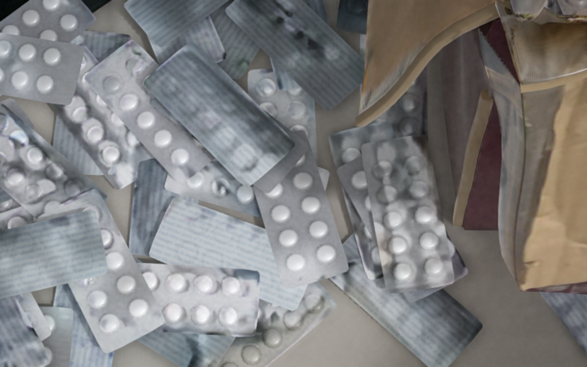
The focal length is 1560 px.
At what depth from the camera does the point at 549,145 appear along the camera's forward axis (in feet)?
1.719

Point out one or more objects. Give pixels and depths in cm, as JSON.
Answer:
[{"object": "blister pack", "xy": [45, 242], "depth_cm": 77.2}]

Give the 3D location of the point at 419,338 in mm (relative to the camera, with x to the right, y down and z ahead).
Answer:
(62, 76, 769)

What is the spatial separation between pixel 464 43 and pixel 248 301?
0.181m

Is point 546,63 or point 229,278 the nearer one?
point 546,63

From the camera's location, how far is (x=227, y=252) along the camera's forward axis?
78.0 centimetres

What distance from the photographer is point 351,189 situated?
2.583 feet

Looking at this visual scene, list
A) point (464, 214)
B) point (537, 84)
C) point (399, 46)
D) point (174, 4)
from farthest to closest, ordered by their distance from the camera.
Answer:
1. point (174, 4)
2. point (464, 214)
3. point (399, 46)
4. point (537, 84)

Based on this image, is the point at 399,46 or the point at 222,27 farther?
the point at 222,27

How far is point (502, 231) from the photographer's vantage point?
58.8 centimetres

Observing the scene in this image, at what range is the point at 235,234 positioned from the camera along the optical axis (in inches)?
30.84

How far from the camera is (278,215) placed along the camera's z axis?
0.782m

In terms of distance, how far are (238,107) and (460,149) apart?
0.117 m

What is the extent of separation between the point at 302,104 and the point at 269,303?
108 mm

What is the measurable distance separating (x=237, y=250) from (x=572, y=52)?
31.8 centimetres

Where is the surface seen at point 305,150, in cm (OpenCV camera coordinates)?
(0.6, -1.7, 79.2)

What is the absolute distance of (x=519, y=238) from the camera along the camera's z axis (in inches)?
22.39

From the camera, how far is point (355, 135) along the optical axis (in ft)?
2.629
